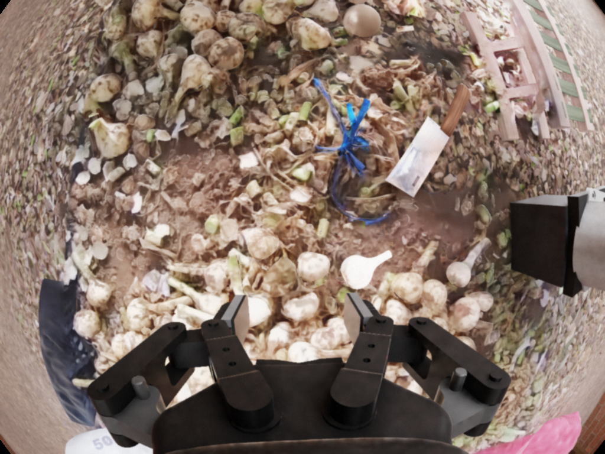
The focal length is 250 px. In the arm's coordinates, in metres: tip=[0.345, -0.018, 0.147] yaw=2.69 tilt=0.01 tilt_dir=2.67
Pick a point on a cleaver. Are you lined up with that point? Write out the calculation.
Cleaver: at (416, 158)
Where the gripper would land: (292, 249)
Error right in the picture ≈ 0.179 m
Error up in the picture ≈ 0.128 m
Picture right, in the arm's axes = (cos(yaw), sin(yaw)) = (cos(2.69), sin(2.69)) = (-0.900, 0.436)
Picture up, in the arm's axes = (-sin(yaw), cos(yaw)) = (-0.436, -0.900)
Move = error right × picture right + error up × picture up = 0.179 × (-0.900, 0.436) + 0.128 × (-0.436, -0.900) = (-0.217, -0.037) m
Target = tip + move = (0.345, -0.018) + (-0.217, -0.037) = (0.128, -0.055) m
Distance to move = √((-0.217)² + (-0.037)²) = 0.220 m
Lined up (within 0.02 m)? 0.220 ≥ 0.02, so no
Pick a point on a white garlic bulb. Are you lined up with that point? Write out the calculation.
White garlic bulb: at (354, 266)
Where the gripper would land: (292, 249)
Error right in the picture ≈ 0.080 m
Error up in the picture ≈ -0.021 m
Picture right, in the arm's axes = (cos(yaw), sin(yaw)) = (cos(2.69), sin(2.69)) = (-0.900, 0.436)
Picture up, in the arm's axes = (-sin(yaw), cos(yaw)) = (-0.436, -0.900)
Move = error right × picture right + error up × picture up = 0.080 × (-0.900, 0.436) + (-0.021) × (-0.436, -0.900) = (-0.063, 0.054) m
Target = tip + move = (0.345, -0.018) + (-0.063, 0.054) = (0.282, 0.036) m
Distance to move = √((-0.063)² + 0.054²) = 0.083 m
Lined up (within 0.02 m)? 0.083 ≥ 0.02, so no
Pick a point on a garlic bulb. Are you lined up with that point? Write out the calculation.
Garlic bulb: at (214, 286)
Where the gripper would land: (292, 249)
Error right in the picture ≈ -0.104 m
Error up in the picture ≈ -0.044 m
Picture right, in the arm's axes = (cos(yaw), sin(yaw)) = (cos(2.69), sin(2.69)) = (-0.900, 0.436)
Picture up, in the arm's axes = (-sin(yaw), cos(yaw)) = (-0.436, -0.900)
Move = error right × picture right + error up × picture up = -0.104 × (-0.900, 0.436) + (-0.044) × (-0.436, -0.900) = (0.113, -0.006) m
Target = tip + move = (0.345, -0.018) + (0.113, -0.006) = (0.458, -0.024) m
Distance to move = √(0.113² + (-0.006)²) = 0.113 m
Lined up (within 0.02 m)? 0.113 ≥ 0.02, so no
